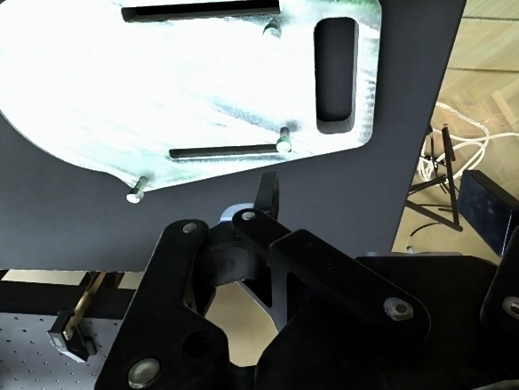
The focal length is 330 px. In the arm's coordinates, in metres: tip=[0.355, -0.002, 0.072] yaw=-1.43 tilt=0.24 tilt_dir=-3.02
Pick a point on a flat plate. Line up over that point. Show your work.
Flat plate: at (204, 64)
Going straight down, the gripper lands at: (339, 88)
Offset right in the picture ≈ -0.098 m
Offset up in the picture ≈ 0.028 m
Picture right, in the arm's axes = (cos(yaw), sin(yaw)) = (cos(-1.43), sin(-1.43)) = (0.140, -0.990)
Picture up, in the arm's axes = (-sin(yaw), cos(yaw)) = (0.990, 0.140)
Move = offset right × picture right + offset up × picture up = -0.098 × (0.140, -0.990) + 0.028 × (0.990, 0.140) = (0.014, 0.101) m
Goal = tip + move = (0.355, -0.002) + (0.014, 0.101) = (0.369, 0.099) m
Distance to move = √(0.014² + 0.101²) = 0.102 m
Lined up before the move (within 0.02 m)? 0.102 ≥ 0.02, so no
